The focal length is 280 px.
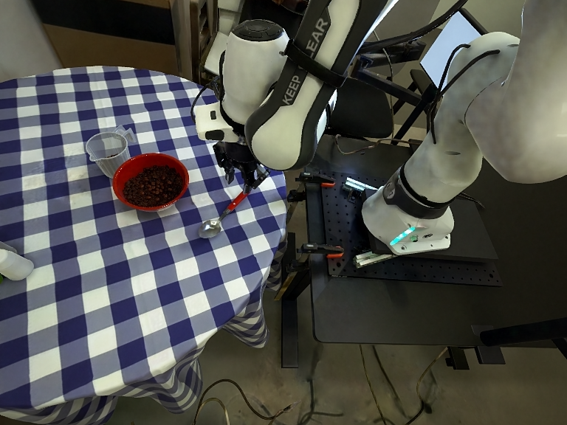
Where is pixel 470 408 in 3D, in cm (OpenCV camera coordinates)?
(86.0, 90.1, 126.7)

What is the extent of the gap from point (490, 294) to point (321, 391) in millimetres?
838

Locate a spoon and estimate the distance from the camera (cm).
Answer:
(206, 229), 65.2 cm

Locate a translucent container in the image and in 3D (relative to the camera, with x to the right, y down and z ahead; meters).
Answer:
(98,154), at (-0.445, -0.139, 0.663)

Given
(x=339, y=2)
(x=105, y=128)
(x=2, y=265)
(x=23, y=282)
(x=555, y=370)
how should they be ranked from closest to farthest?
(x=339, y=2) < (x=2, y=265) < (x=23, y=282) < (x=105, y=128) < (x=555, y=370)

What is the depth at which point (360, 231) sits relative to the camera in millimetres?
692

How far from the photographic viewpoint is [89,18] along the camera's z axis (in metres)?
1.17

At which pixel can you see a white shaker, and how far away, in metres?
[21, 268], 0.519 metres

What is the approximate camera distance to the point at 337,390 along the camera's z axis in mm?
1200

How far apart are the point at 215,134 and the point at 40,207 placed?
464mm

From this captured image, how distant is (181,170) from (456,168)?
583 millimetres

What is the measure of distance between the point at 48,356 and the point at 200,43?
125.0 centimetres

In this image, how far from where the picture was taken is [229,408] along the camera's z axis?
109.7 centimetres

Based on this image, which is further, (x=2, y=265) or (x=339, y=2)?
(x=2, y=265)

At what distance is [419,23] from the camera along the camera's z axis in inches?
57.17

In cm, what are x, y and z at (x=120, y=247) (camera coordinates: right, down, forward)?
(-35.5, 7.7, 60.1)

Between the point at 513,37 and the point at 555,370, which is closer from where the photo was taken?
the point at 513,37

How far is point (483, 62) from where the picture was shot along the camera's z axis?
38.9 centimetres

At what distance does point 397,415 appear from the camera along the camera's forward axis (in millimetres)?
1195

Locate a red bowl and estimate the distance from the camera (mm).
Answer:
(142, 162), 678 mm

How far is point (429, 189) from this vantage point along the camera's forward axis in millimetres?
496
